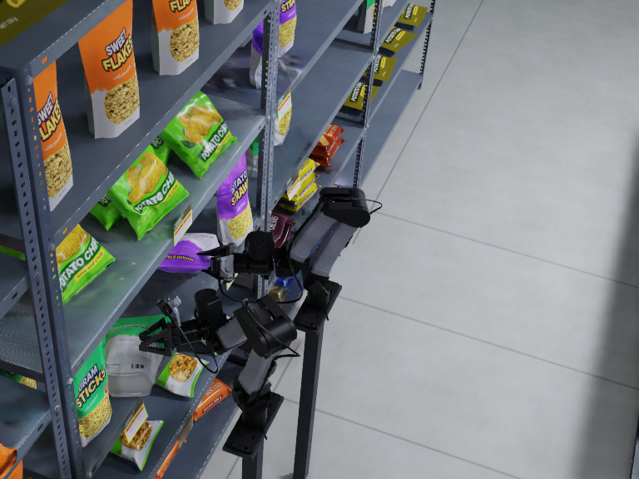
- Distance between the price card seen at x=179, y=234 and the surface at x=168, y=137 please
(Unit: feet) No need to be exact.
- ~1 foot
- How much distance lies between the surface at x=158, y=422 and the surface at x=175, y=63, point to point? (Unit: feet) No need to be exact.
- ~4 feet
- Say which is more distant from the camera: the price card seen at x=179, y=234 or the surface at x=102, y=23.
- the price card seen at x=179, y=234
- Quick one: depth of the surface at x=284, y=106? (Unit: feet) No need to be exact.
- ~10 feet
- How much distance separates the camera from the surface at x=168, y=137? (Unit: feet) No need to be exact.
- ~8 feet
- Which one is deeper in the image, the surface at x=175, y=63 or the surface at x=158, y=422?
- the surface at x=158, y=422
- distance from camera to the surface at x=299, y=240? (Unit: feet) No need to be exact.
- ~8 feet
